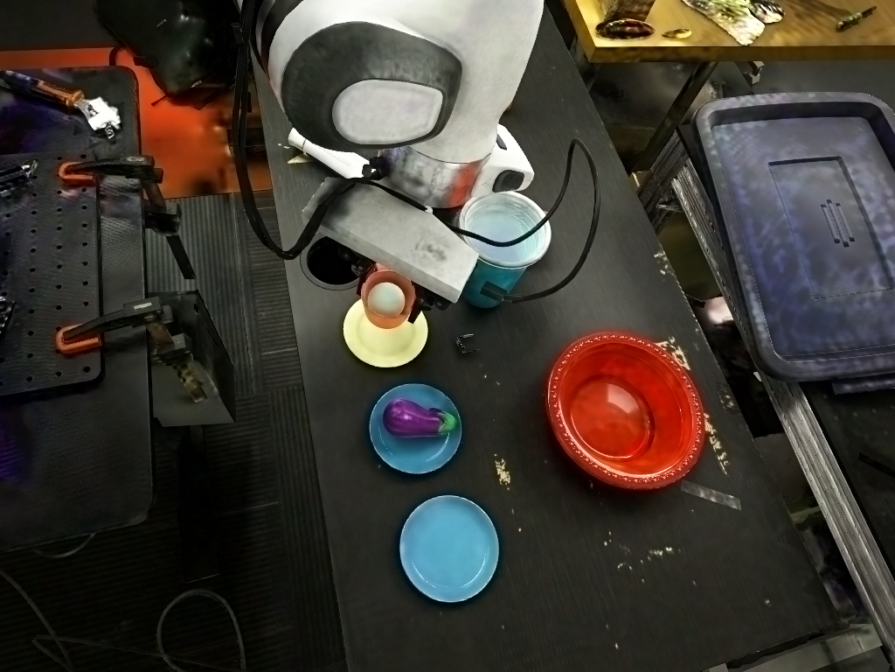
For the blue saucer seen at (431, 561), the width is 10 cm.
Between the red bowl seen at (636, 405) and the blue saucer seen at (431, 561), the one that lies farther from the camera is the red bowl.
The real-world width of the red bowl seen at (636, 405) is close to 18 cm.
